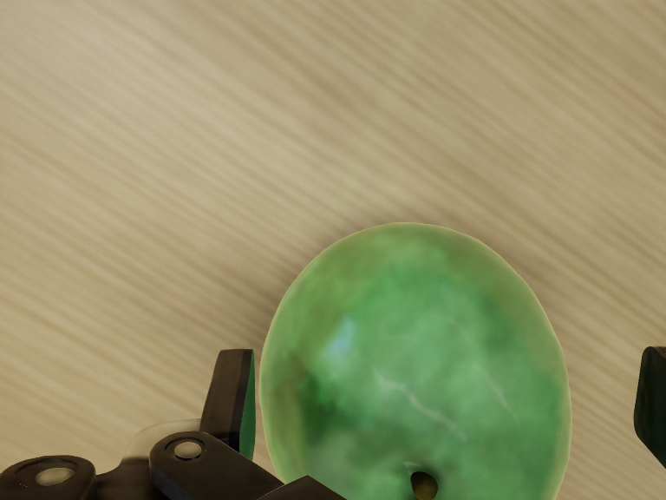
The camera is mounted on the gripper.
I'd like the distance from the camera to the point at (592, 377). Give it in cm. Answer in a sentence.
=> The point at (592, 377) appears at a camera distance of 22.6 centimeters.
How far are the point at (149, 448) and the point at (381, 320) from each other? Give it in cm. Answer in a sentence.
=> The estimated distance from the point at (381, 320) to the point at (149, 448) is 5.4 centimeters.
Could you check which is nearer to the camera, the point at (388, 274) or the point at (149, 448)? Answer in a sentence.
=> Between the point at (388, 274) and the point at (149, 448), the one closer to the camera is the point at (149, 448).
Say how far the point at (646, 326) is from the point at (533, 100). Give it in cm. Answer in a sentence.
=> The actual distance between the point at (646, 326) and the point at (533, 100) is close to 8.0 centimeters.
